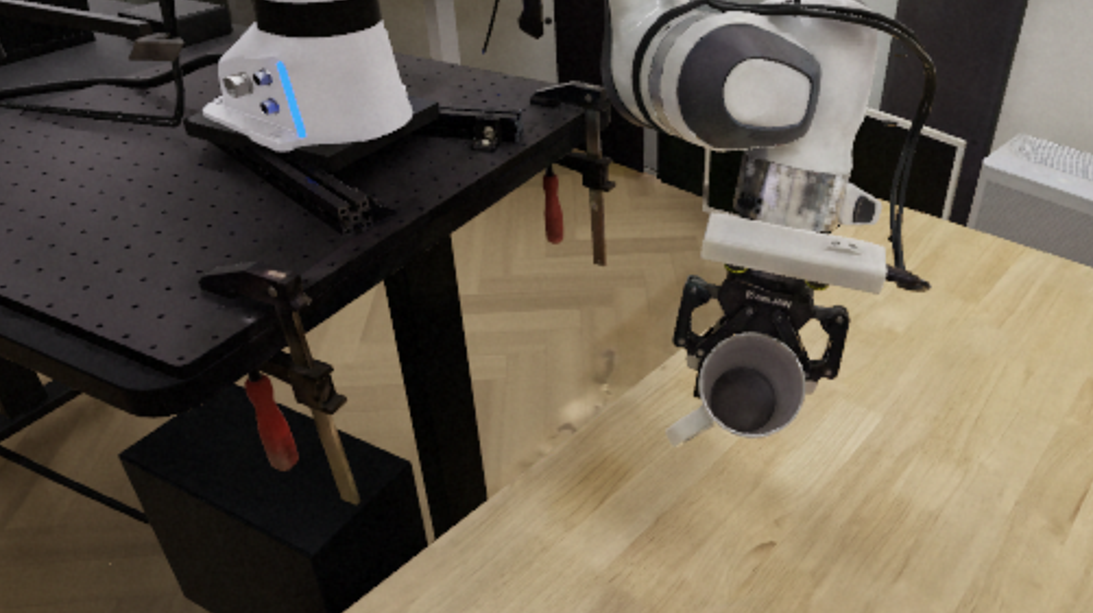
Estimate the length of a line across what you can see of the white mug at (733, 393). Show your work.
Physical size: about 8.1 cm
Edges: (728, 338), (738, 437)
Size in the image = sqrt((738 - 728)^2 + (437 - 338)^2) = 100 px
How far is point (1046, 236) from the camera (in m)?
1.840
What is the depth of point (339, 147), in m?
0.841
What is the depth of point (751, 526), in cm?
76.8
